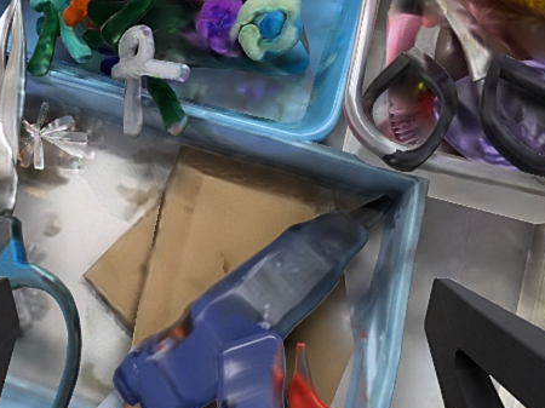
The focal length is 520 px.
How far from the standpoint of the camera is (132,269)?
9.10 inches

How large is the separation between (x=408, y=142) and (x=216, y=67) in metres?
0.088

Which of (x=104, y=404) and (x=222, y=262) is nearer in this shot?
(x=104, y=404)

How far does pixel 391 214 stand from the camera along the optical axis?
24.5 cm

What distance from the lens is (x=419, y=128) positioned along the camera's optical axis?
211 mm

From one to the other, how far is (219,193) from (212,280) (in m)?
0.039

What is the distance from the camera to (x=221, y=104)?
253mm

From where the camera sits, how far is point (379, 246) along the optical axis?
243mm

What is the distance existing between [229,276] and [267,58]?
9.6 cm

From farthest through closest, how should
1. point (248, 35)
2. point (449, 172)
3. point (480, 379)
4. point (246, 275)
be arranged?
point (248, 35)
point (246, 275)
point (449, 172)
point (480, 379)

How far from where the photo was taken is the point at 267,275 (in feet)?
0.670

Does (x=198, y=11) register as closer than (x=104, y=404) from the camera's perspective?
No

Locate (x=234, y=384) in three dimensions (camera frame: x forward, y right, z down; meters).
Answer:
(0.186, -0.014, 0.062)

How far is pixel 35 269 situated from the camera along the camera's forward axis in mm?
191

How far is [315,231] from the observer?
21.8 cm

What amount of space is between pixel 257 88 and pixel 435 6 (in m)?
0.087

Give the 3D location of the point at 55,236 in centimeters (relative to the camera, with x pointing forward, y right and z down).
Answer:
(23.3, -10.0, 1.5)
